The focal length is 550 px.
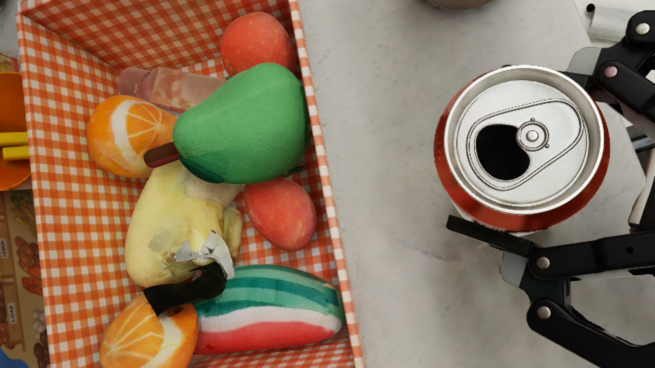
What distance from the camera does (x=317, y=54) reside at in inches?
15.38

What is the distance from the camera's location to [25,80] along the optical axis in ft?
1.087

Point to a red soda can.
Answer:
(492, 163)

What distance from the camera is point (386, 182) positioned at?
36.7 centimetres

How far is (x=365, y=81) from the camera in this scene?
379 mm

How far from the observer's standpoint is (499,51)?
0.359m

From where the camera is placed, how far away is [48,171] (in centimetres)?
33.0

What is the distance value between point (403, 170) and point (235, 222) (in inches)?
4.70

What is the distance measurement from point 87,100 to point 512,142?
28.6 centimetres

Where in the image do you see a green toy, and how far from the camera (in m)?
(241, 140), 0.299 m

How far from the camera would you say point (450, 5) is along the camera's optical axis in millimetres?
358

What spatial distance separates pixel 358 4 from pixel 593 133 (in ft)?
0.769

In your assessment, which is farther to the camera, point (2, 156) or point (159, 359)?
point (2, 156)

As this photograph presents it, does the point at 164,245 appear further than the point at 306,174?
No

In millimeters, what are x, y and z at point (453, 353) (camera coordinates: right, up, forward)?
(79, -107, 344)

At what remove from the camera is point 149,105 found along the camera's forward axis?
1.207 feet

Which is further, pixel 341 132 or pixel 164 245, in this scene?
pixel 341 132

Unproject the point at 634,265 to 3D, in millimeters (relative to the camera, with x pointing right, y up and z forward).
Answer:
(107, -28, 190)

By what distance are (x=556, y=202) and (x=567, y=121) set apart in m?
0.030

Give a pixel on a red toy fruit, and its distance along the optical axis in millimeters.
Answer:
(293,217), 340 millimeters
